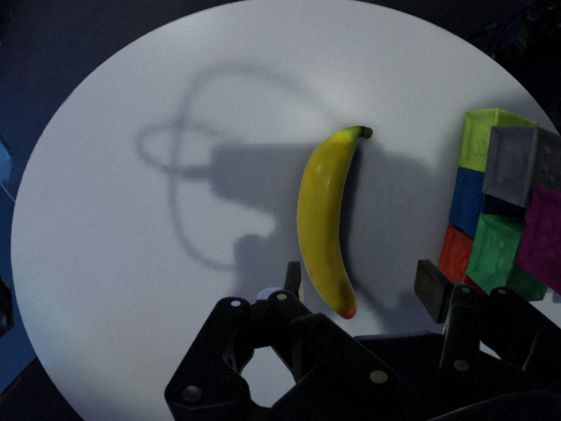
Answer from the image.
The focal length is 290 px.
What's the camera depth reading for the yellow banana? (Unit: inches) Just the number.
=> 8.9
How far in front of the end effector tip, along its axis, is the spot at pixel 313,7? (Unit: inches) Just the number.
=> 3.9
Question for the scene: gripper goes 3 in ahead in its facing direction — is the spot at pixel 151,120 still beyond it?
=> yes
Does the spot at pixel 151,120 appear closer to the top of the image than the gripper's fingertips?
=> yes
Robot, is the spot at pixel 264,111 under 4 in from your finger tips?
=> no
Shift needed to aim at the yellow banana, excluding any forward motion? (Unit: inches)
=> 0.8 to the left / 0.3 up
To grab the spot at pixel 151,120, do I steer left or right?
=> left
